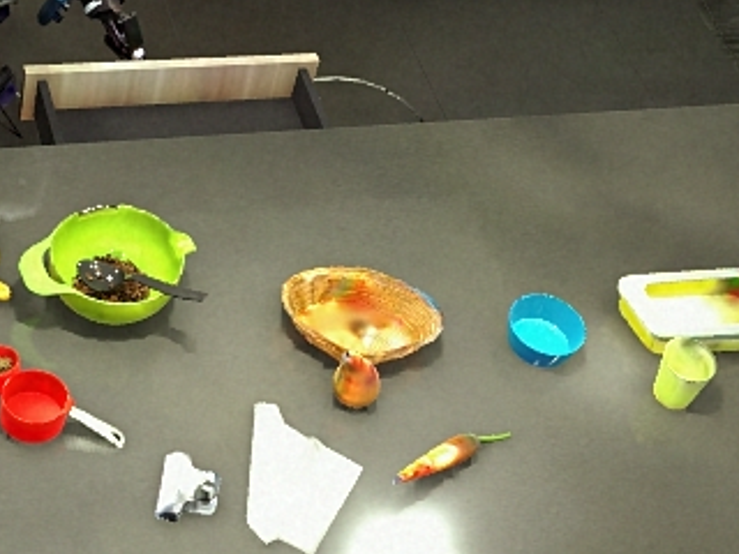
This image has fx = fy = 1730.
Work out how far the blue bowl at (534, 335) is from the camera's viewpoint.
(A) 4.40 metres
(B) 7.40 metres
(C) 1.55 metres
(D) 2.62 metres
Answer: D
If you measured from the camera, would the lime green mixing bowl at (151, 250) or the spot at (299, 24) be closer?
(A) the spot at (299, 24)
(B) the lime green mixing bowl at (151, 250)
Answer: B
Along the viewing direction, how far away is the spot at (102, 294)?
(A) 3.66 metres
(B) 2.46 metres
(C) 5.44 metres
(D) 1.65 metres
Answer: B
